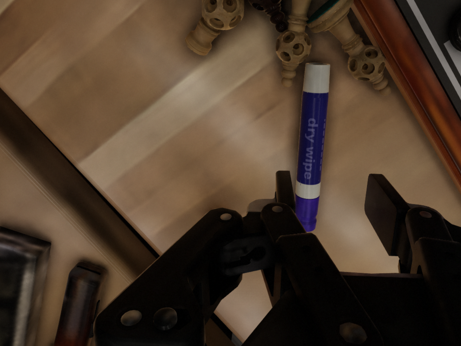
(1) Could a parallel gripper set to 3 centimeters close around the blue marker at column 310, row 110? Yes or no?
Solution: yes
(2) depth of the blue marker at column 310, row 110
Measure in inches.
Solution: 8.3 inches
